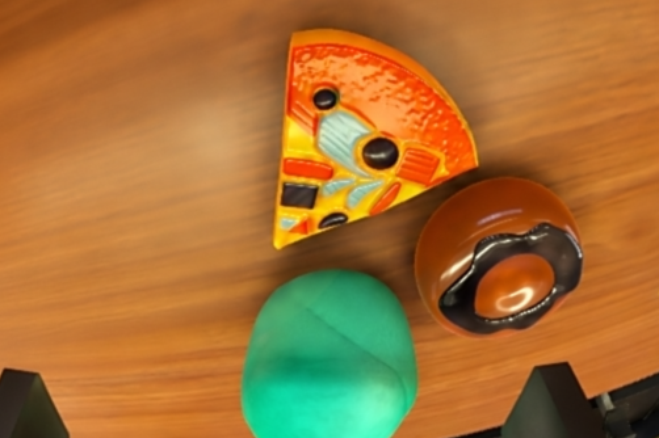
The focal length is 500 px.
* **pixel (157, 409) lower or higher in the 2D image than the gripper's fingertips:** Lower
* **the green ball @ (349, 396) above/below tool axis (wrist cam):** Down by 2 inches
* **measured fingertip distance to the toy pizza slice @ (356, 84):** 3 inches
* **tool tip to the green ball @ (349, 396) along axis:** 1 inch
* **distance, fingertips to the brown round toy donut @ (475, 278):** 3 inches
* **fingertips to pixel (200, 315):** 4 inches
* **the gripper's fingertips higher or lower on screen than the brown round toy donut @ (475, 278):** Lower
